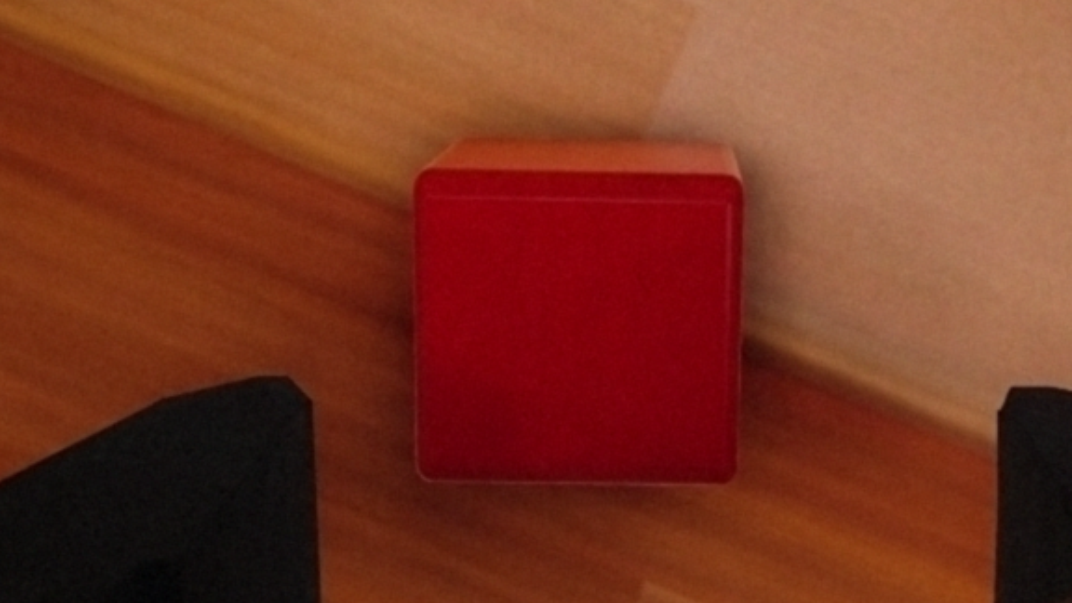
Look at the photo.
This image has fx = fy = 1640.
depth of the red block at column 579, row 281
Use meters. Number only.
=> 0.147
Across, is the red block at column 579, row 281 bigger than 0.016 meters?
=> yep
